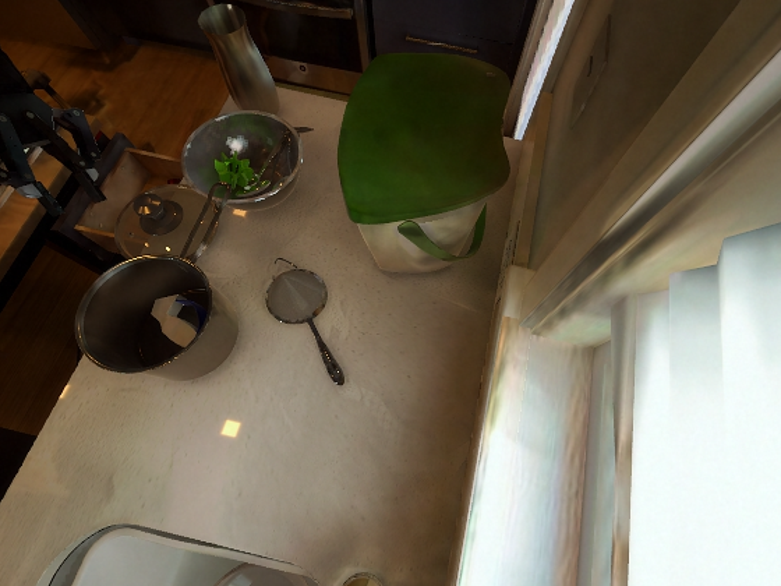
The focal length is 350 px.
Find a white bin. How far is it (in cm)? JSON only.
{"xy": [424, 205], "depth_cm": 39.6}
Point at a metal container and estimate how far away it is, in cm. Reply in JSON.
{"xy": [226, 39], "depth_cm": 56.4}
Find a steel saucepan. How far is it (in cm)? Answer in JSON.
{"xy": [120, 343], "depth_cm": 51.3}
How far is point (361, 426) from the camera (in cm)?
53.3
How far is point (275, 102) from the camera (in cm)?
69.0
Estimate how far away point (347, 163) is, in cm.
41.9
